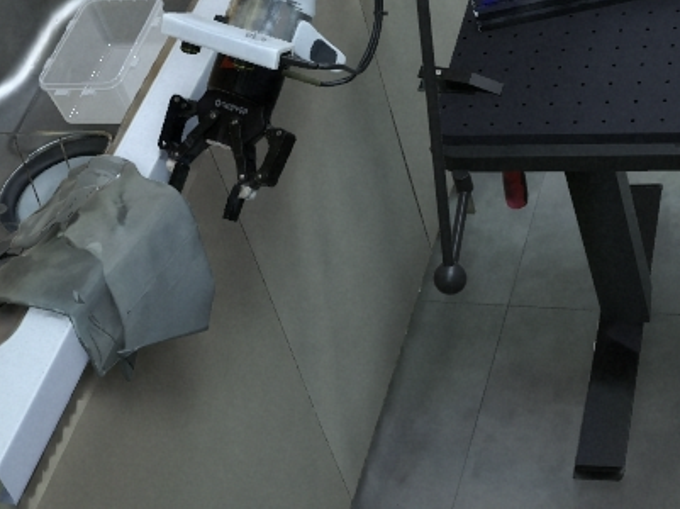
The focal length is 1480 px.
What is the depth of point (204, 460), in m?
1.666
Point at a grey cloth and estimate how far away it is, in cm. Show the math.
Position in the image: (172, 301)
Opposite edges: (59, 184), (205, 330)
Apparent span = √((205 - 59)² + (330 - 184)²) = 206 px
Real span ≈ 22.3 cm
Depth = focal length × real span / apparent span = 1480 × 22.3 / 206 = 160.2 cm
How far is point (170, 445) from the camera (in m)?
1.588
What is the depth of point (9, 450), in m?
1.291
